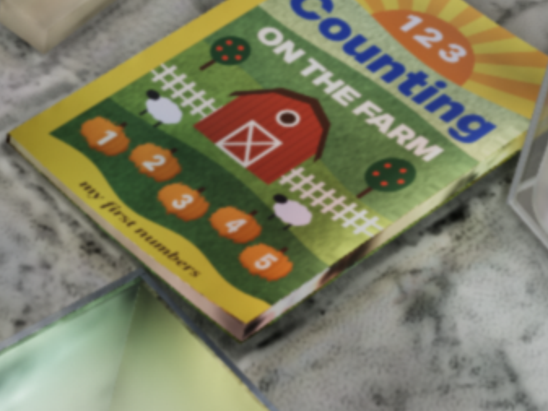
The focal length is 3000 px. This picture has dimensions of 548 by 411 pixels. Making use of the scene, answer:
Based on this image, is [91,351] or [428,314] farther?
[428,314]

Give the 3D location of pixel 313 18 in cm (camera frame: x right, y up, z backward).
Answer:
(1.5, 7.4, -119.1)

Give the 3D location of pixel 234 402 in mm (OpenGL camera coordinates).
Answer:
(-12, -62, -939)

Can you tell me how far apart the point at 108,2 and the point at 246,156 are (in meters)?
0.097

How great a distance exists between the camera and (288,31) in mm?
1184

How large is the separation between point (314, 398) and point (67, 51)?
0.604 ft

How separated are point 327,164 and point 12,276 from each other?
12.9 centimetres

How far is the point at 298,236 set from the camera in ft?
3.629

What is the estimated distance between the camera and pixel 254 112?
115.3cm

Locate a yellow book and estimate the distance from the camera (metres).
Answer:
(274, 135), 1.145 metres

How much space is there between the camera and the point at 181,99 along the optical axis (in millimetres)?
1154

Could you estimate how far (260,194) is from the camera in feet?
3.683

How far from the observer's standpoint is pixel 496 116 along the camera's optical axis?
3.793 ft

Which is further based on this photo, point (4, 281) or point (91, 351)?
point (4, 281)

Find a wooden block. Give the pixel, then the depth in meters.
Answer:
[43,23], 1.158 meters

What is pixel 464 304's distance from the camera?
3.679 feet

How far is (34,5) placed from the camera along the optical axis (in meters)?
1.163

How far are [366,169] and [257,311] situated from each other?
8.8 centimetres
